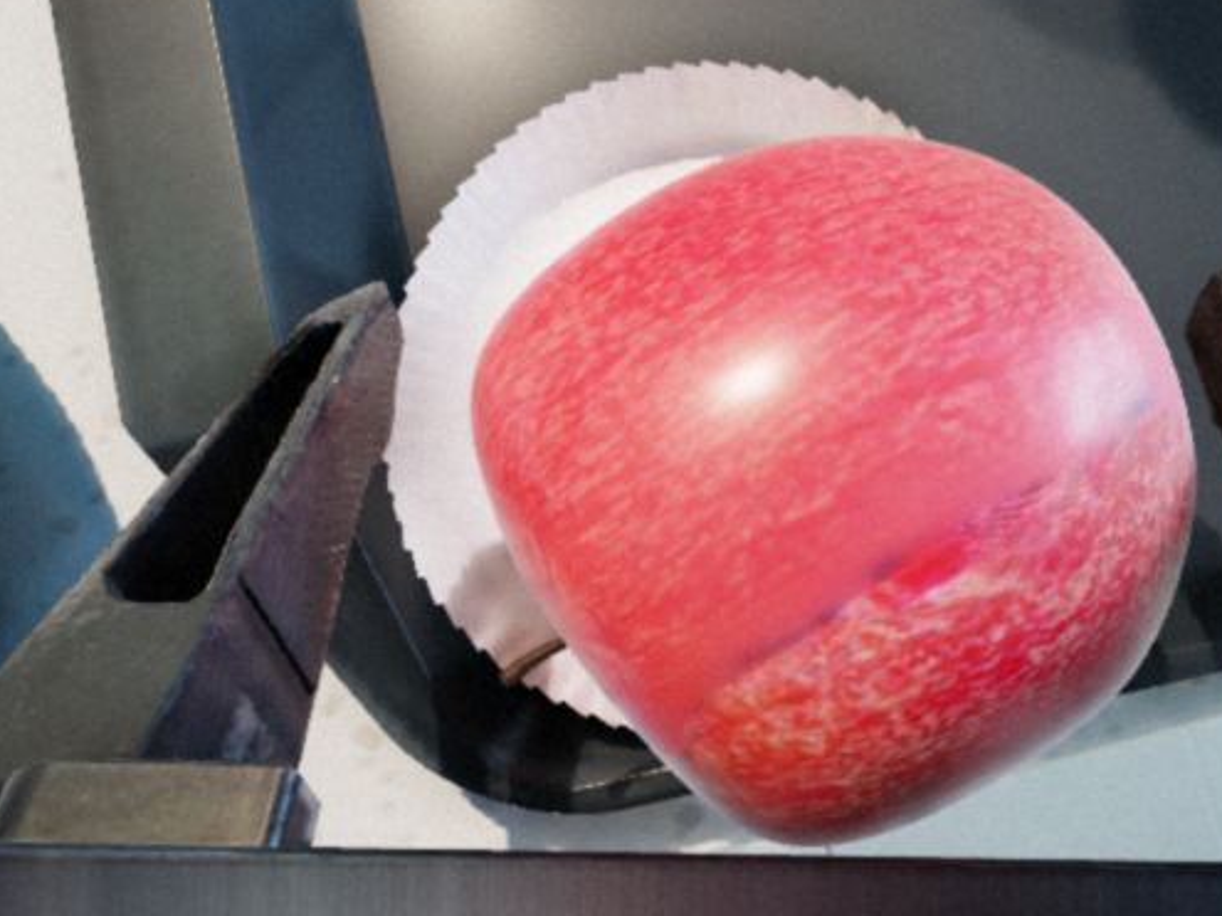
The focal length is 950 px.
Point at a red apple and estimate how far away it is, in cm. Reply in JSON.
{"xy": [768, 401], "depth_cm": 8.1}
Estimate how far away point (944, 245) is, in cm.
8.6
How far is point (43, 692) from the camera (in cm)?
7.3
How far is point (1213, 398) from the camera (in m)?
0.114
